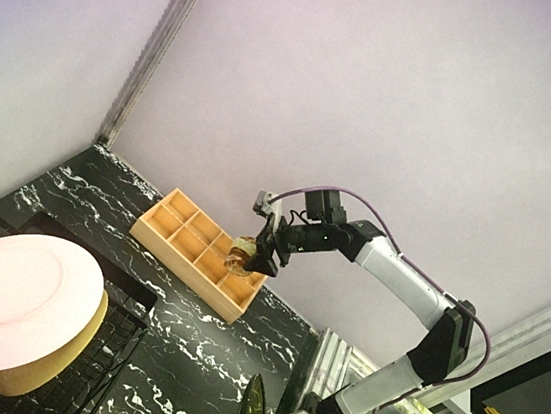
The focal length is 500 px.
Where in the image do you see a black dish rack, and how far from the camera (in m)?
(114, 271), 0.930 m

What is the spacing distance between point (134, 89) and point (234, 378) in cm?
68.8

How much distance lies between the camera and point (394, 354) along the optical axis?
1.313 m

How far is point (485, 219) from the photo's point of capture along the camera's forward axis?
105.4 centimetres

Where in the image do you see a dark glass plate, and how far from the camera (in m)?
[255, 396], 0.644 m

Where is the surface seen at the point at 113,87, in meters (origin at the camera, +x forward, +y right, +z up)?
(1.125, -0.366, 0.270)

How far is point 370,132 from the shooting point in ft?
3.432

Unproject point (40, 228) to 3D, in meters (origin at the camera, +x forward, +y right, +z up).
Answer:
(0.924, -0.437, -0.040)

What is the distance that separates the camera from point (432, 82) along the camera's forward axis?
0.958 m

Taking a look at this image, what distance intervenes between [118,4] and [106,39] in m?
0.086

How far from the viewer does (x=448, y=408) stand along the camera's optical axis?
1475 millimetres

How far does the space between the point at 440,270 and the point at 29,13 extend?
0.951 meters

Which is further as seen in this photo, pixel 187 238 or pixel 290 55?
pixel 187 238

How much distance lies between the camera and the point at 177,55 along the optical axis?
1.111 meters

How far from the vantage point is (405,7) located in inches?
35.90

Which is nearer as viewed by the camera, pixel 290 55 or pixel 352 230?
pixel 352 230

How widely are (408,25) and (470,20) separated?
108 mm

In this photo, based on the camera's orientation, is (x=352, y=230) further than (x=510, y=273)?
No

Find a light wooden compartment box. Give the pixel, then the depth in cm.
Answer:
[188,256], 115.9 cm

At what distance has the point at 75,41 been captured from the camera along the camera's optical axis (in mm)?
814
